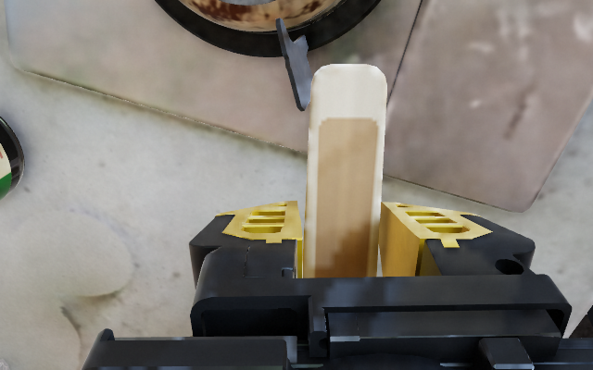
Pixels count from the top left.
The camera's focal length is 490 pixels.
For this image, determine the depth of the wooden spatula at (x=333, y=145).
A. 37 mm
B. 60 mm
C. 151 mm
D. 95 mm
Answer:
C.
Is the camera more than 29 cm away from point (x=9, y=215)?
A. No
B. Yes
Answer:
B.
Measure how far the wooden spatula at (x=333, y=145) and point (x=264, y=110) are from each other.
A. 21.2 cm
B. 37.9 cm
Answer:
A.
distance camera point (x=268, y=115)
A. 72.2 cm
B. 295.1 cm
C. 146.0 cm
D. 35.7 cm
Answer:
D.
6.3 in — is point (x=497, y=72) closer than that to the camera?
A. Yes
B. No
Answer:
B.
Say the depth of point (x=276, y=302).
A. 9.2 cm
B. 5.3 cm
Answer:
A.
